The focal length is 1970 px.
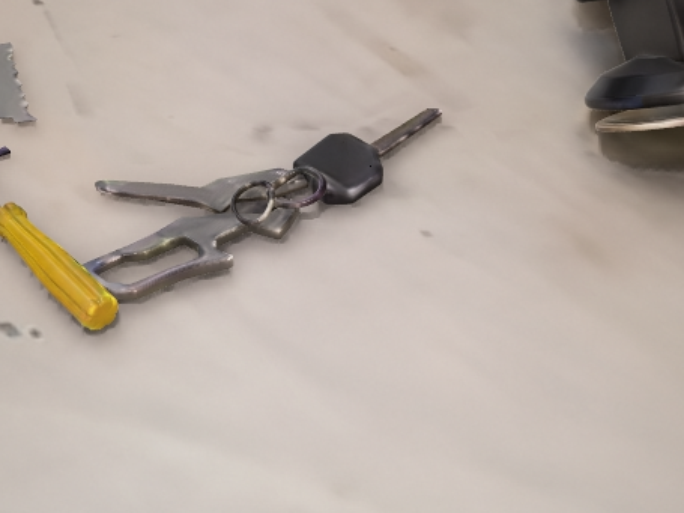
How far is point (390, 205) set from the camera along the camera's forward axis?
2.096 ft

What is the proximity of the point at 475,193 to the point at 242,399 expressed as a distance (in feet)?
0.38

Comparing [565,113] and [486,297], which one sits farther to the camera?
[565,113]

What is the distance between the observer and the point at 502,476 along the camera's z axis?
0.56 metres

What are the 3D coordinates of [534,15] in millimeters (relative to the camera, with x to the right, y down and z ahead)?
(69, -87, 710)

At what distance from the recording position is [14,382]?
0.58m

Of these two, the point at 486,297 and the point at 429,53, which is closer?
the point at 486,297

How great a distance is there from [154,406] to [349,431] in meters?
0.06

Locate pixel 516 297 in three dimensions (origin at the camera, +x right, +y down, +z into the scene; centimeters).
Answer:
(5.4, 1.3, 61.0)

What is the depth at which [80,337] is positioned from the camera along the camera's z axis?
59.6 cm

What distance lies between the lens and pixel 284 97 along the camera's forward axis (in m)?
0.68

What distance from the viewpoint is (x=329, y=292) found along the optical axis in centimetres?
61.1

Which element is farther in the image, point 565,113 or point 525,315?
point 565,113

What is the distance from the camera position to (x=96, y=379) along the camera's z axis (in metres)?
0.58

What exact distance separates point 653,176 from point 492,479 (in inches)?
5.53

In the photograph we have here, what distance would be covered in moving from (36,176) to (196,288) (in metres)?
0.07

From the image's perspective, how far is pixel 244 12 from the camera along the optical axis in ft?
2.33
